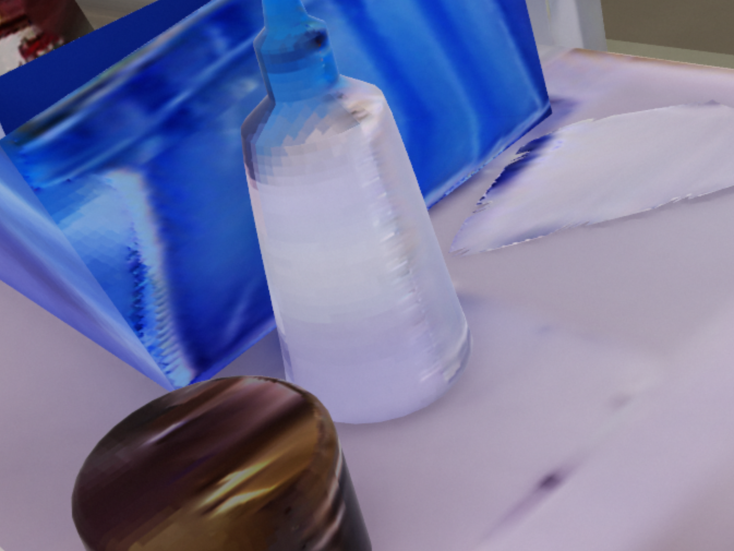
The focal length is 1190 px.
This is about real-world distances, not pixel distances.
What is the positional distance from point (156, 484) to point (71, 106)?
0.111m

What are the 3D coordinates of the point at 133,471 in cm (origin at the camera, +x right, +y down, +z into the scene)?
(-5.9, 5.0, 30.2)

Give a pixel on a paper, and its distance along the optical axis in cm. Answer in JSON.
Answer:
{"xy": [574, 154], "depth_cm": 49.1}

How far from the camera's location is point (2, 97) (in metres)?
0.601

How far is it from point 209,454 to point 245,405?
20mm

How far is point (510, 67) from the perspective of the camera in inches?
20.00

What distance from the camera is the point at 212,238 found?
393 millimetres

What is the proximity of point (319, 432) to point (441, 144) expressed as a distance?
204 millimetres

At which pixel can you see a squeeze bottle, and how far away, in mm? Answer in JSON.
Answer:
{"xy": [344, 327], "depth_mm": 359}

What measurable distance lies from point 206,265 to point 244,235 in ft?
0.060

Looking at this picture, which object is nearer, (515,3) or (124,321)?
(124,321)

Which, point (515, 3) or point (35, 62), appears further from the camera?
point (35, 62)

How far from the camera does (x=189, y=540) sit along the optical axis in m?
0.275

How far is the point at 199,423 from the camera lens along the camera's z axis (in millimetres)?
313

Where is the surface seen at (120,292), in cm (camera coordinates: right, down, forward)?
(-7.7, 0.5, 36.9)

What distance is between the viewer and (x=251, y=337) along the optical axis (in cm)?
42.7

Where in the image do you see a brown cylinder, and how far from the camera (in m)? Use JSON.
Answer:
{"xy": [218, 501], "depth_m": 0.285}

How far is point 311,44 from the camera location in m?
0.333

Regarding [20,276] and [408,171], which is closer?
[408,171]

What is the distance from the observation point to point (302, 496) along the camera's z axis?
0.282 metres
